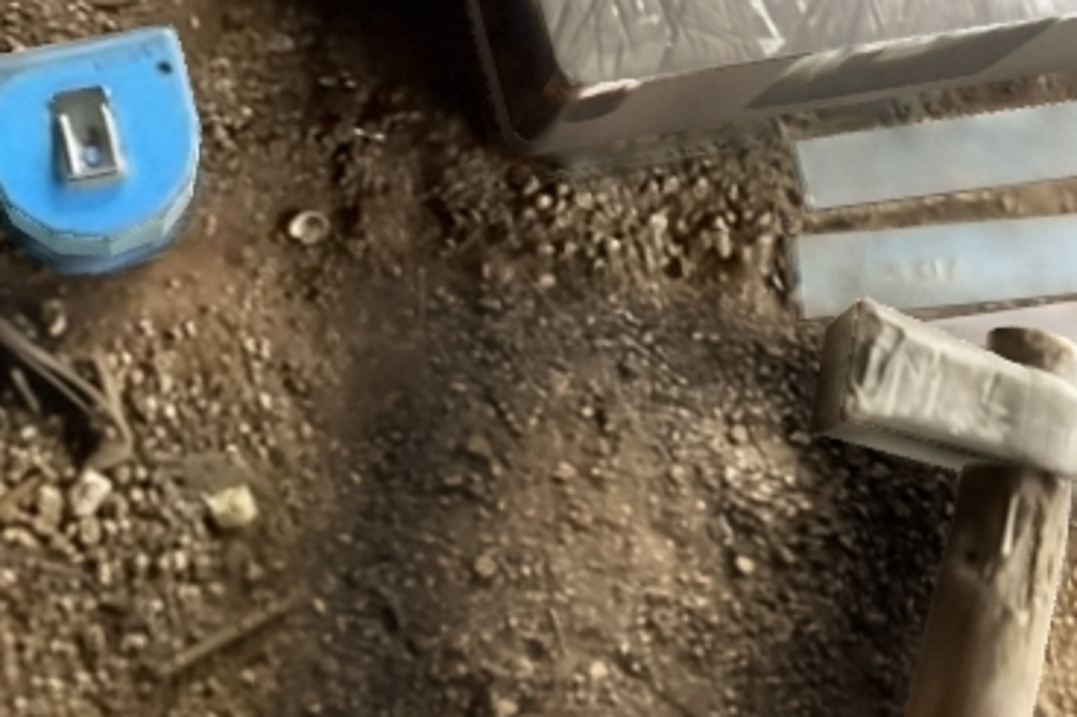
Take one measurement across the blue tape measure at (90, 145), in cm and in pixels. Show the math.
Physical size: about 6.3 cm
Edge pixels: (71, 41), (111, 256)
Size in pixels = sqrt((111 - 71)^2 + (256 - 41)^2) = 219 px
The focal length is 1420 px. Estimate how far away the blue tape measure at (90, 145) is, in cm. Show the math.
Depth = focal length * physical size / size in pixels = 1420 * 6.3 / 219 = 40.8 cm
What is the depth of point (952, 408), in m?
0.417
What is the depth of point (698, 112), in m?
0.442
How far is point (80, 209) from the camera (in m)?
0.395
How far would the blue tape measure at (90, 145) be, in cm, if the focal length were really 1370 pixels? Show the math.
Depth = focal length * physical size / size in pixels = 1370 * 6.3 / 219 = 39.4 cm
